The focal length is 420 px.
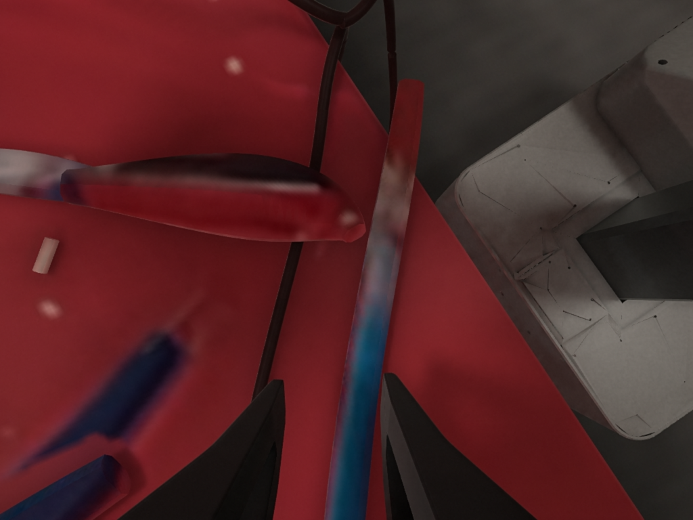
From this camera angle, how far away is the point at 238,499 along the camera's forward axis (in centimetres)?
6.8

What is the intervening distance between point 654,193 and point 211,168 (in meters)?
0.68

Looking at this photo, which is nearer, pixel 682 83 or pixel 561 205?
pixel 682 83

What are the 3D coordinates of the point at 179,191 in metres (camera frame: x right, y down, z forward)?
(-0.056, -0.023, 0.139)

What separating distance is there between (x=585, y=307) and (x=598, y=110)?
31.8cm

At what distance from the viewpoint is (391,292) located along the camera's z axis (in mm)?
147

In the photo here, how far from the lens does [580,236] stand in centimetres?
65.5

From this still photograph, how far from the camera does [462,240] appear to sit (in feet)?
2.45

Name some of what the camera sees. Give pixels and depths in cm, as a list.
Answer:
- short pale cylinder [43,256]: 15.3 cm
- long blue rod [359,401]: 14.3 cm

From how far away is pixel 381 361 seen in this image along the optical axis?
0.478 ft

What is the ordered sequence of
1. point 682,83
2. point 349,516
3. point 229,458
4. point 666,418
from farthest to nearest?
point 666,418
point 682,83
point 349,516
point 229,458

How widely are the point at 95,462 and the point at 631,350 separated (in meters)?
0.73

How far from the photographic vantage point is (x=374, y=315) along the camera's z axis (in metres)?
0.14

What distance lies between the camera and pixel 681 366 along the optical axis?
636 millimetres

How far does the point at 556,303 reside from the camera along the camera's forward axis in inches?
25.46

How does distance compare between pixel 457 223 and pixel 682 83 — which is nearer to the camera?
pixel 682 83

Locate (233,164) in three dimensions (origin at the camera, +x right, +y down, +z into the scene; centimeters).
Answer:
(-3.8, -3.2, 14.0)

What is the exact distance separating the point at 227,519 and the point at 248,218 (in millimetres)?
94
